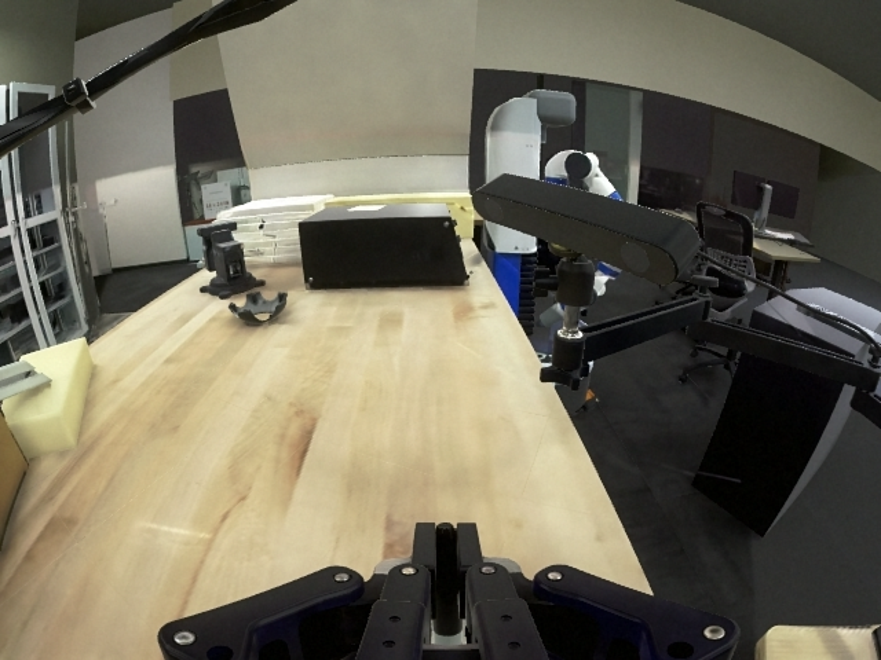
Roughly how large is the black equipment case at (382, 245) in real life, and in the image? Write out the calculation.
True size: about 32.6 cm
Edge pixels: (300, 248), (459, 243)
Apparent size = sqrt((459 - 300)^2 + (248 - 243)^2) = 159 px
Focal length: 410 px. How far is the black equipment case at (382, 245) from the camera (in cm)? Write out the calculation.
Depth = focal length * true size / apparent size = 410 * 32.6 / 159 = 84.1 cm
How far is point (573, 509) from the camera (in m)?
0.315
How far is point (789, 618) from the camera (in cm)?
74.4
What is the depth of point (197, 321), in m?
0.700
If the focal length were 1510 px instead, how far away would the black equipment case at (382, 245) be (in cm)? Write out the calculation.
Depth = focal length * true size / apparent size = 1510 * 32.6 / 159 = 309.6 cm
